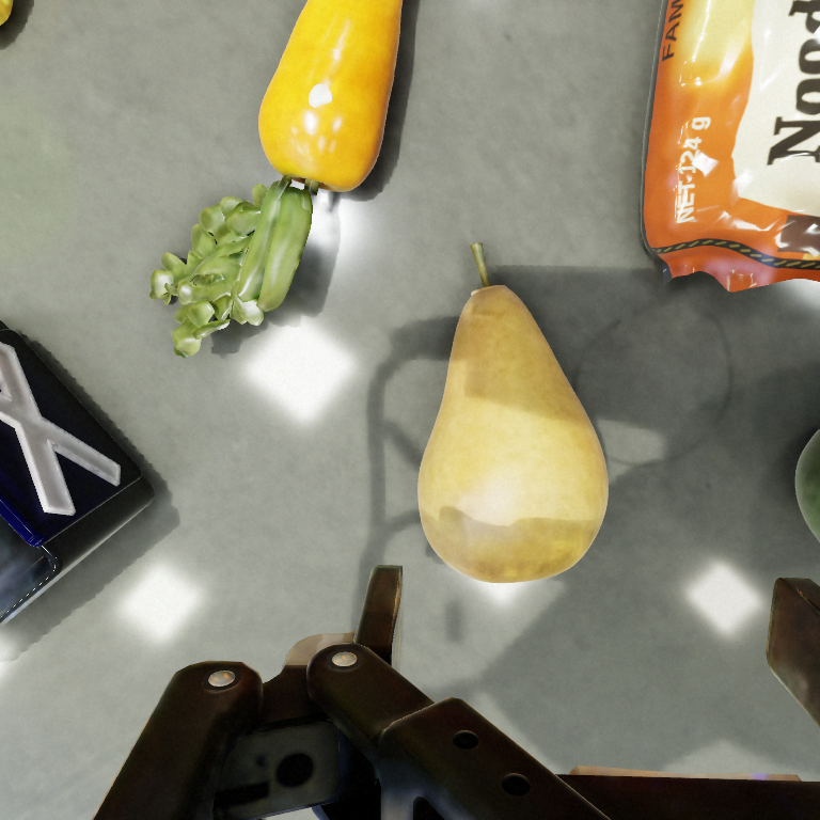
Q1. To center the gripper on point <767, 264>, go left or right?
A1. Right

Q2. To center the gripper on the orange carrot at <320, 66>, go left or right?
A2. Left

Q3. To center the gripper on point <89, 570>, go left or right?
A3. Left

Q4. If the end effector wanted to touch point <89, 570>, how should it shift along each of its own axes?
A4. 18.1 cm to the left; 4.9 cm down; 10.8 cm forward

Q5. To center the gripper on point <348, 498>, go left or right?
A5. Left

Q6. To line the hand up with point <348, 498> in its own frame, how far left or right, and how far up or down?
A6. 7.0 cm to the left; 1.5 cm down

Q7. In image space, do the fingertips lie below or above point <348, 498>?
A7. Below

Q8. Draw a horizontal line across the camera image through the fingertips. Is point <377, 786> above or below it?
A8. Below

